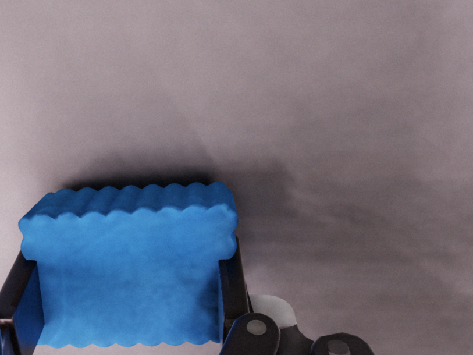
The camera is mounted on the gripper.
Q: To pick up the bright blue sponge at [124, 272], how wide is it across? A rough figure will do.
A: 5 centimetres, roughly.
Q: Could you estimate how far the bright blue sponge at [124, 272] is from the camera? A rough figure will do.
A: 15 centimetres.
